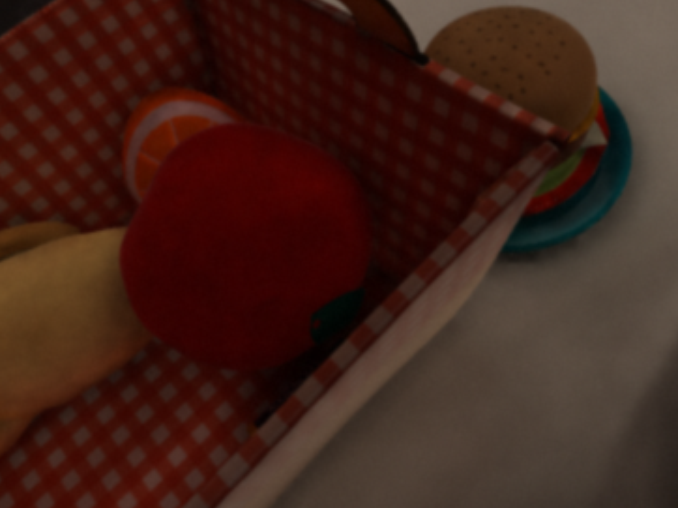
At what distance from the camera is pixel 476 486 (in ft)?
0.73

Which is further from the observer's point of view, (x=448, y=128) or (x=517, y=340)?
(x=517, y=340)

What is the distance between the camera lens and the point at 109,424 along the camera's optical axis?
25.1 centimetres

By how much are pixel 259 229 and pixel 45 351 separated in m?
0.09

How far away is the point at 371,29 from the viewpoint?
191mm

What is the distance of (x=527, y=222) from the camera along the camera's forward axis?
10.21 inches

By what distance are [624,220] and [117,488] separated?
8.29 inches

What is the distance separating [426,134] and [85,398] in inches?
6.34

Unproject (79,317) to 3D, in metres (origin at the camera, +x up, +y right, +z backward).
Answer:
(-0.020, -0.086, -0.226)

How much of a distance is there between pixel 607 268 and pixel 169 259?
6.31 inches

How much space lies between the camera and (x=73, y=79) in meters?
0.25

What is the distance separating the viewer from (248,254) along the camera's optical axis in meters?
0.19

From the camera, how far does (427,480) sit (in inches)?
8.92

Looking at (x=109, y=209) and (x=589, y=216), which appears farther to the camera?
(x=109, y=209)

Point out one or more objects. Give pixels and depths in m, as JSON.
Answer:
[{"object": "yellow plush", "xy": [21, 353], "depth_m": 0.220}, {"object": "red plush", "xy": [208, 248], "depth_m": 0.192}]

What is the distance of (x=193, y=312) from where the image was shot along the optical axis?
196mm

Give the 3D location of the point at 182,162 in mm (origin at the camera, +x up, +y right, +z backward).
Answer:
(29, -47, -202)
